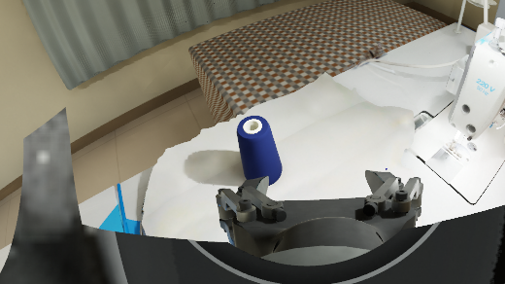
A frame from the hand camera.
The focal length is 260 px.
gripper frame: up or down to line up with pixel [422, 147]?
down

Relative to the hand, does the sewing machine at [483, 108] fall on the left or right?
right

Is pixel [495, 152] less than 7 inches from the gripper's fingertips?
no

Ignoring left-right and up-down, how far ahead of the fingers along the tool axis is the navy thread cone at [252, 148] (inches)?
3.4 inches

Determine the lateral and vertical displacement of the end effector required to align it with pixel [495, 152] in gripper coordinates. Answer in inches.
15.0 inches to the right and 1.1 inches down

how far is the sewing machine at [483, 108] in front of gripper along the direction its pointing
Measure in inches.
3.9 inches

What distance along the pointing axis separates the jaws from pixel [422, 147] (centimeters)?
22.8 centimeters

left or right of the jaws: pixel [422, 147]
right

